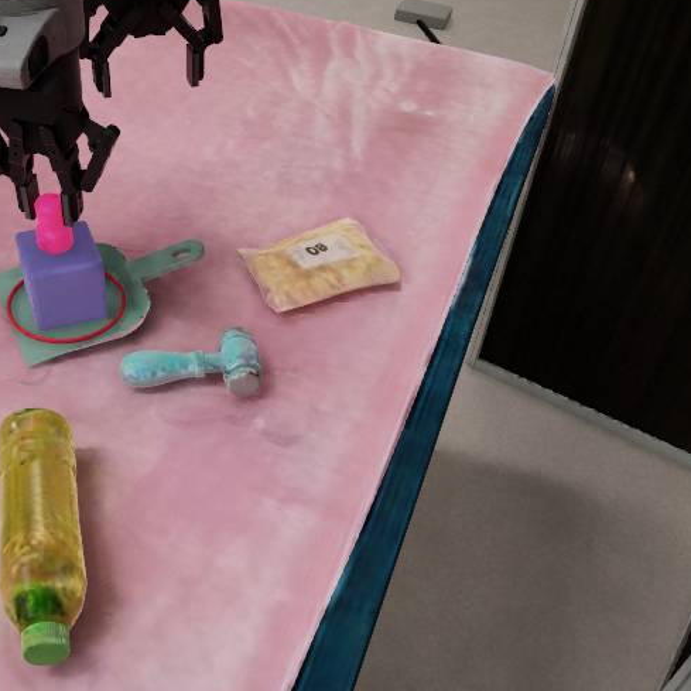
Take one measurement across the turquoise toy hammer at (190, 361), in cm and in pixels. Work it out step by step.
Physical span: about 12.4 cm
Edge pixels: (121, 361), (260, 361)
Span in pixels = 260 - 121 = 139 px
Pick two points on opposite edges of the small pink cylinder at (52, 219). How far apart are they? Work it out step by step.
Physical span: about 5.4 cm
Edge pixels: (49, 192), (56, 252)
Span in pixels = sqrt((56 - 49)^2 + (252 - 192)^2) = 60 px
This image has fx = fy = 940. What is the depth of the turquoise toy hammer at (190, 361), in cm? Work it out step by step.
Distance from the camera = focal length * physical span / span in pixels = 940 * 12.4 / 139 = 83.9 cm
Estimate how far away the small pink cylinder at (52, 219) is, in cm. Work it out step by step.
Distance from the camera = focal length * physical span / span in pixels = 940 * 5.4 / 60 = 84.6 cm
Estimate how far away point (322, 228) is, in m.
1.034
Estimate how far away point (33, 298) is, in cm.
86.9
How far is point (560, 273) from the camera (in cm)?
172.9
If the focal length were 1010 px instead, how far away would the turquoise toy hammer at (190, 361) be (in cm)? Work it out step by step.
Distance from the camera = focal length * physical span / span in pixels = 1010 * 12.4 / 139 = 90.1 cm
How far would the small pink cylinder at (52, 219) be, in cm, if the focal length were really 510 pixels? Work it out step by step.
Distance from the camera = focal length * physical span / span in pixels = 510 * 5.4 / 60 = 45.9 cm
